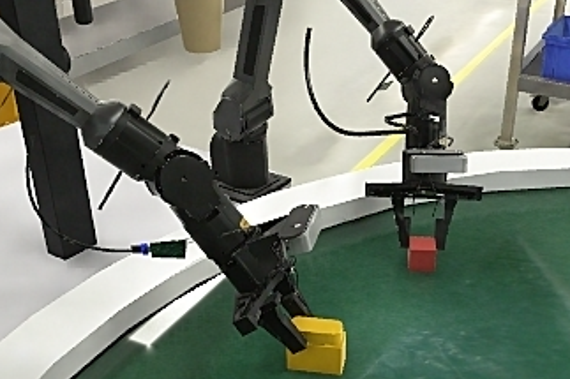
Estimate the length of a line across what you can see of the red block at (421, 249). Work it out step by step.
Actual size ~ 4.8 cm
Edges: (421, 236), (421, 271)
Size in the image = 271 - 236 = 35 px
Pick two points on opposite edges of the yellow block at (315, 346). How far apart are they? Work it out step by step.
Actual size ~ 6.1 cm
Edges: (313, 371), (319, 319)
Size in the image = sqrt((319 - 313)**2 + (371 - 319)**2) = 52 px
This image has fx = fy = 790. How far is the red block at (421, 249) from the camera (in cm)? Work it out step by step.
Distance = focal length * actual size / size in the image = 790 * 4.8 / 35 = 108.3 cm
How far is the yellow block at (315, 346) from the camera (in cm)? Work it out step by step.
Distance = focal length * actual size / size in the image = 790 * 6.1 / 52 = 92.7 cm
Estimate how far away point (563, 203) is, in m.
1.283
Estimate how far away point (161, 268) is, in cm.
101.0
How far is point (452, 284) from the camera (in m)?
1.069
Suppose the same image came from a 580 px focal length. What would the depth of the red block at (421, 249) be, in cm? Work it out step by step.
Distance = focal length * actual size / size in the image = 580 * 4.8 / 35 = 79.5 cm
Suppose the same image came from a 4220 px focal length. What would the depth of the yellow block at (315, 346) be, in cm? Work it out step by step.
Distance = focal length * actual size / size in the image = 4220 * 6.1 / 52 = 495.0 cm
